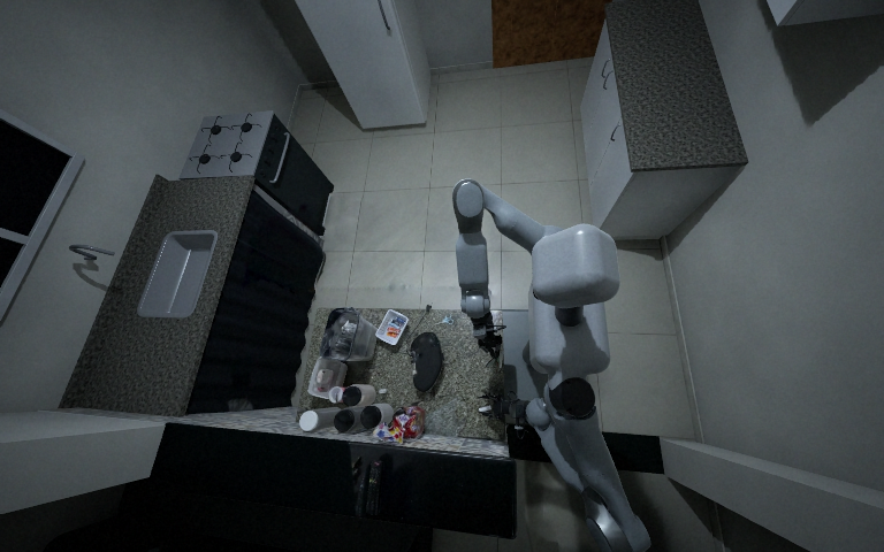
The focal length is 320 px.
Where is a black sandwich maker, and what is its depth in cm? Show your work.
Location: (427, 351)
Opposite edges: (424, 332), (430, 388)
Apparent span = √((430 − 424)² + (388 − 332)²) = 56 px
Physical span ≈ 25.2 cm
Depth = focal length × physical span / apparent span = 320 × 25.2 / 56 = 144.0 cm
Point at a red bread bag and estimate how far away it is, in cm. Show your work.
Location: (411, 428)
Opposite edges: (385, 441), (423, 410)
Apparent span = √((423 − 385)² + (441 − 410)²) = 49 px
Physical span ≈ 21.1 cm
Depth = focal length × physical span / apparent span = 320 × 21.1 / 49 = 137.8 cm
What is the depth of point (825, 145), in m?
1.11
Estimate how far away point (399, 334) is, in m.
1.54
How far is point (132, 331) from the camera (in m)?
1.71
